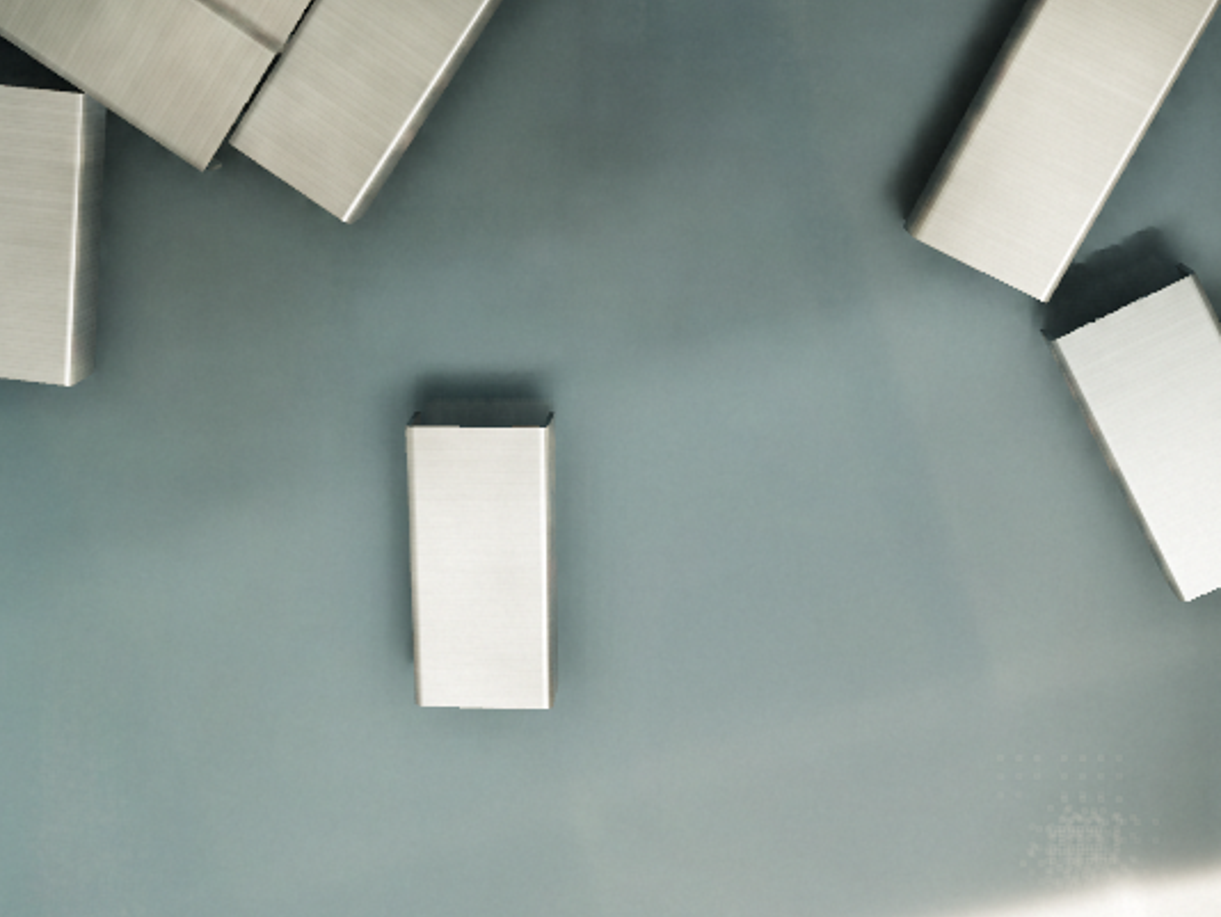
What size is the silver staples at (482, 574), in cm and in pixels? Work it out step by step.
Actual size: about 2.6 cm
Endpoints: (480, 425), (484, 706)
Size in the image = sqrt((484 - 480)^2 + (706 - 425)^2) = 281 px
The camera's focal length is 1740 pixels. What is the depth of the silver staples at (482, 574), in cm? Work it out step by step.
Depth = focal length * actual size / size in the image = 1740 * 2.6 / 281 = 16.1 cm
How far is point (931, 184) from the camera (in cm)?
14.9
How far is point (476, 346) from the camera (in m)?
0.159
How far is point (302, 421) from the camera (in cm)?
16.3
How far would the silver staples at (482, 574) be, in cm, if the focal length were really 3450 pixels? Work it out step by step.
Depth = focal length * actual size / size in the image = 3450 * 2.6 / 281 = 31.9 cm
